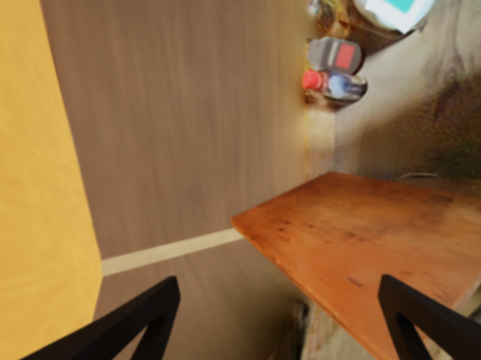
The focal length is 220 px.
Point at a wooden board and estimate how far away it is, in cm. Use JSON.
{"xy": [418, 243], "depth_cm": 30.9}
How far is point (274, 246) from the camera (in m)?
0.379
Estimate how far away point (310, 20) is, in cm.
53.5
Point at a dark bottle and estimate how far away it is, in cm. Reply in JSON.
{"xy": [337, 86], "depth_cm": 50.1}
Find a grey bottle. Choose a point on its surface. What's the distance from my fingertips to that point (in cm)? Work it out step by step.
Where the fingertips would meet: pixel (278, 286), depth ≈ 10.3 cm
Grey bottle: pixel (332, 56), depth ≈ 48.5 cm
Ahead = object depth - fingertip depth = 48.5 - 10.3 = 38.2 cm
Right of the fingertips ≈ 12.8 cm
Down from the fingertips ≈ -34.0 cm
Straight-line distance = √(ahead² + right² + down²) = √(38.2² + 12.8² + (-34.0)²) = 52.7 cm
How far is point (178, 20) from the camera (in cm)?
39.8
